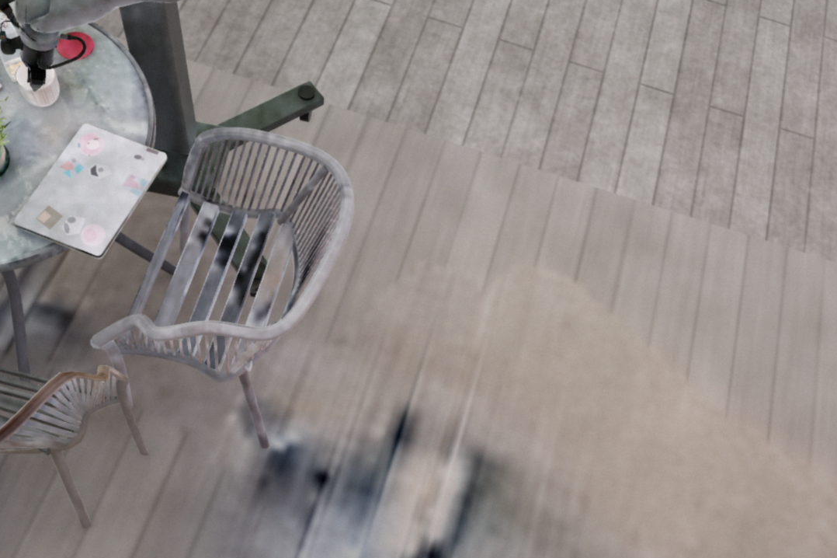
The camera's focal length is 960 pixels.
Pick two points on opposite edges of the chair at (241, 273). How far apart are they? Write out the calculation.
Actual span ≈ 62.0 cm
Endpoints: (192, 367), (309, 144)
Apparent span = √((309 - 192)² + (367 - 144)²) = 252 px
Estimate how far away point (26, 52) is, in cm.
207.8
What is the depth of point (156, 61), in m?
2.54
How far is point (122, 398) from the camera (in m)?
2.27
